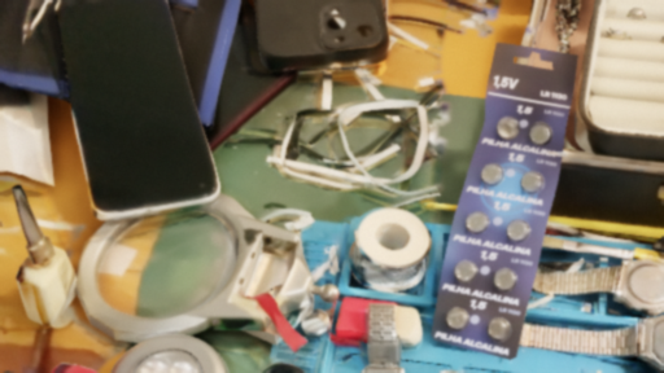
Q: Compute the depth of the silver watch at (383, 316) in camera coordinates. Measure in inches.
A: Looks like 36.0 inches.
Q: How far away does the white spool at (389, 262) sit from the point where this was shot, in inches?
A: Roughly 36.4 inches from the viewpoint.
Q: What's the camera's distance to the small white bottle at (51, 294), in inches?
A: 36.7 inches.
Q: Compute the depth of the spot at pixel (344, 338) in camera coordinates. Measure in inches.
A: 36.4 inches or so.
